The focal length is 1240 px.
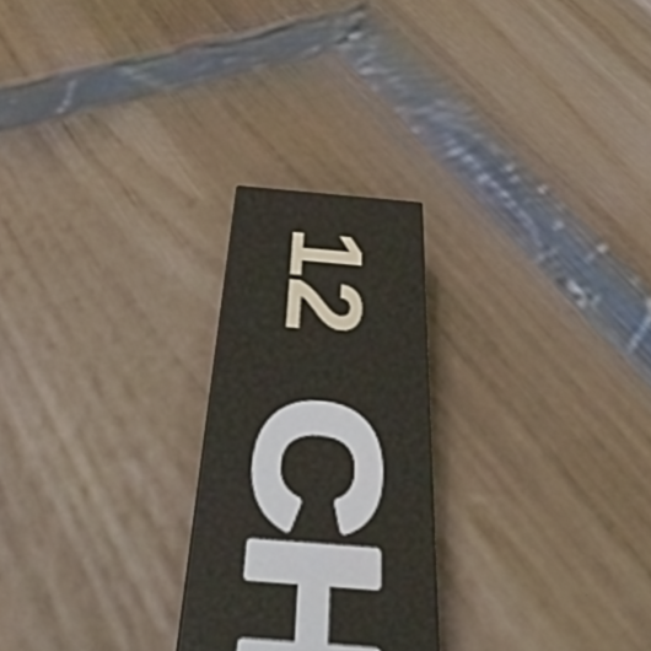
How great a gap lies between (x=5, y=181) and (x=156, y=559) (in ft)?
0.38

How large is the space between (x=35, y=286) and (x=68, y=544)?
0.07 m

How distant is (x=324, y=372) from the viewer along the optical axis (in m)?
0.25

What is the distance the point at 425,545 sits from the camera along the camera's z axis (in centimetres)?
22.1

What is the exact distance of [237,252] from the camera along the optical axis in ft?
0.87

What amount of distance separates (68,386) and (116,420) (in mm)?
14

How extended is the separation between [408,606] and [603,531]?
0.06 m

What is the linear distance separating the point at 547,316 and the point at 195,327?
83mm

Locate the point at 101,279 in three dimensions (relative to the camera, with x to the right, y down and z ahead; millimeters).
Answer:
(-52, -11, 288)

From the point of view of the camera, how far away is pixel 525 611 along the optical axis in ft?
0.79

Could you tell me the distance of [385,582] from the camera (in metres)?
0.21

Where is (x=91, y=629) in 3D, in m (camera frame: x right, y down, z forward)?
(-0.042, 0.055, 0.229)

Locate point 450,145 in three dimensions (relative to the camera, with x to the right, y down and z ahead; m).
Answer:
(0.034, -0.049, 0.334)

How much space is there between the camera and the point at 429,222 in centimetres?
31.2

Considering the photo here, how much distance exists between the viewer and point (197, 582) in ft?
0.70

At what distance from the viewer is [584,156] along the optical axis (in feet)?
1.10

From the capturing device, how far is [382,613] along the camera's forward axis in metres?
0.21
